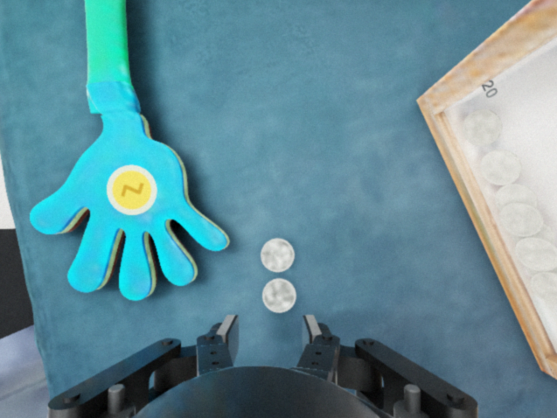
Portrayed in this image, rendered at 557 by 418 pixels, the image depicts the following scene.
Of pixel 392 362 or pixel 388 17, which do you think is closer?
pixel 392 362

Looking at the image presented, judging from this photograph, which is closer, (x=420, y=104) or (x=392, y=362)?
(x=392, y=362)

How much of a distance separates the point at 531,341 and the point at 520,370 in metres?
0.02

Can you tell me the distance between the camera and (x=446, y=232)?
0.24 meters

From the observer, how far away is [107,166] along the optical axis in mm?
218

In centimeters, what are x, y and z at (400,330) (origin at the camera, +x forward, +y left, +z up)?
(23.5, -9.0, -9.0)

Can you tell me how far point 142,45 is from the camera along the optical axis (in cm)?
24.2

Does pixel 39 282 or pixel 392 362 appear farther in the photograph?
pixel 39 282

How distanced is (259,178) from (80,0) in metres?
0.19

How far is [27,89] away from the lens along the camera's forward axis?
241mm

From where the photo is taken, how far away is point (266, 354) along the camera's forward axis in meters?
0.23

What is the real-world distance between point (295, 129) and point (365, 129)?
53mm

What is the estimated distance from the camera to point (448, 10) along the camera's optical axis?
0.24 m

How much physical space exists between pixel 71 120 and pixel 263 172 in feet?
0.49

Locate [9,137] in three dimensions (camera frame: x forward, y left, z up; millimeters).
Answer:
(240, 203, 54)

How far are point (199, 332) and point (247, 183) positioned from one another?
4.58 inches

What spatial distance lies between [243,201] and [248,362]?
0.389ft

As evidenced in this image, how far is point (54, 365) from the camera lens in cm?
23.4

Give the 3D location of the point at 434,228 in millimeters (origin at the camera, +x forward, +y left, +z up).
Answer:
(238, -116, -15)

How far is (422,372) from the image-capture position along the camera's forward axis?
0.12 m

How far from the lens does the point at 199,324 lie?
0.23 meters
